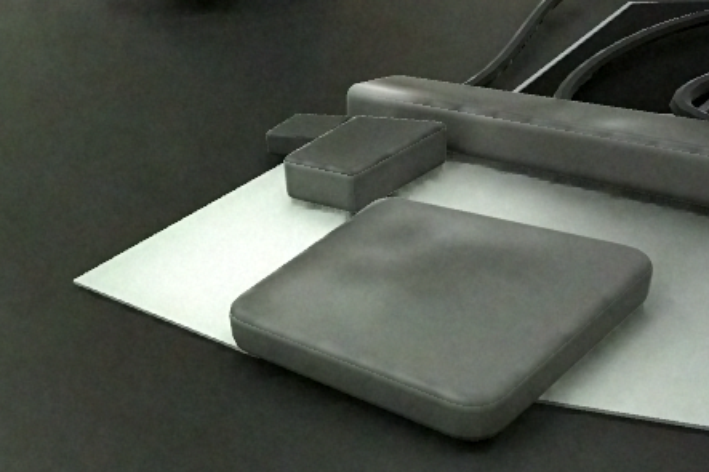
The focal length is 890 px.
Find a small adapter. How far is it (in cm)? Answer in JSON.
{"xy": [336, 164], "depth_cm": 26.3}
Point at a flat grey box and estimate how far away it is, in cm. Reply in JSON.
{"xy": [456, 327], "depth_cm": 19.3}
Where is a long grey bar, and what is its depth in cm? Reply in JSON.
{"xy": [703, 165], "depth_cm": 23.5}
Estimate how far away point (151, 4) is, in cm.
51.1
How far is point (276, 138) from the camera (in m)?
0.305
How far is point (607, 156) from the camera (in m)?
0.252
